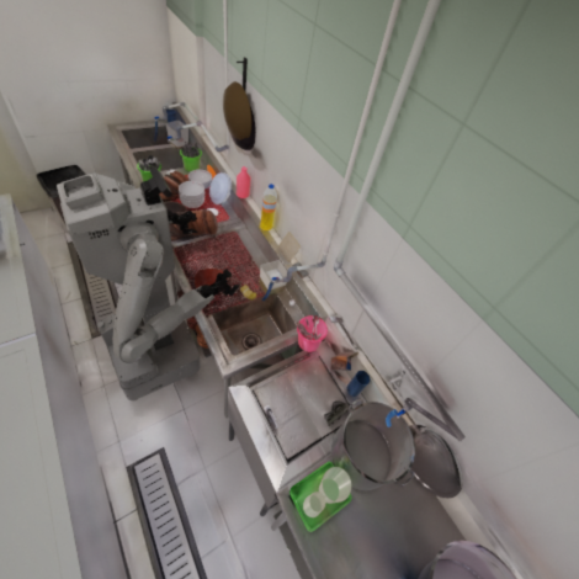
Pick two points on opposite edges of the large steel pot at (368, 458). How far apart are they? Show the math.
True span ≈ 34.7 cm
Edges: (332, 444), (413, 444)
Span in the image = 413 − 332 = 81 px
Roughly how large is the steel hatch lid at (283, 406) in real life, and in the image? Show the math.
True span ≈ 35.1 cm
Edges: (270, 380), (304, 448)
Span in the image = √((304 − 270)² + (448 − 380)²) = 76 px
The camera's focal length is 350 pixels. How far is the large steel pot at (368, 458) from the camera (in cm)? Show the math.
Depth = focal length × true span ÷ span in the image = 350 × 34.7 ÷ 81 = 149.9 cm
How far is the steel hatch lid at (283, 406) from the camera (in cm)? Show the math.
Depth = focal length × true span ÷ span in the image = 350 × 35.1 ÷ 76 = 161.6 cm
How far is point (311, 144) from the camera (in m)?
1.681
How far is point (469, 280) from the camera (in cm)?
114.6
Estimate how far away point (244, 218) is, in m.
2.475
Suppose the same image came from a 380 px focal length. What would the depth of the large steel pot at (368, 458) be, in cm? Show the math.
Depth = focal length × true span ÷ span in the image = 380 × 34.7 ÷ 81 = 162.8 cm
